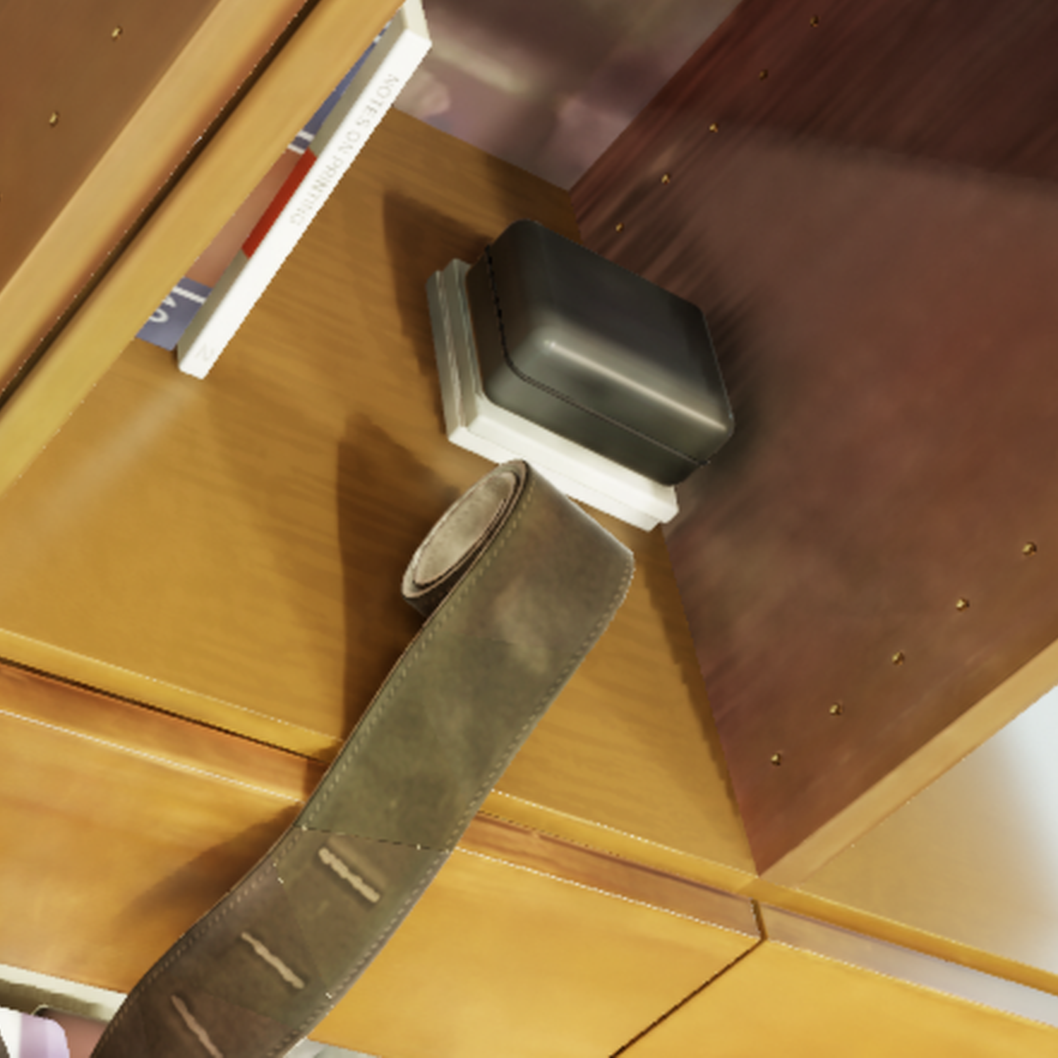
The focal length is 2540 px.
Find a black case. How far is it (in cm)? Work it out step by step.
Position in the image: (660, 397)
Edges: (465, 287), (733, 426)
Span in the image = sqrt((733 - 465)^2 + (426 - 287)^2) = 302 px
Real span ≈ 11.8 cm
Distance = focal length * real span / span in the image = 2540 * 11.8 / 302 = 99.2 cm
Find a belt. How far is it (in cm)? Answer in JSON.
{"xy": [514, 533], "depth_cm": 84.4}
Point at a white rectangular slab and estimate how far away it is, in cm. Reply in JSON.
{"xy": [548, 452], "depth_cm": 97.5}
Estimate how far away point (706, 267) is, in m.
1.06
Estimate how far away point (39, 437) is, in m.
0.70
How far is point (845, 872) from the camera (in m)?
0.95
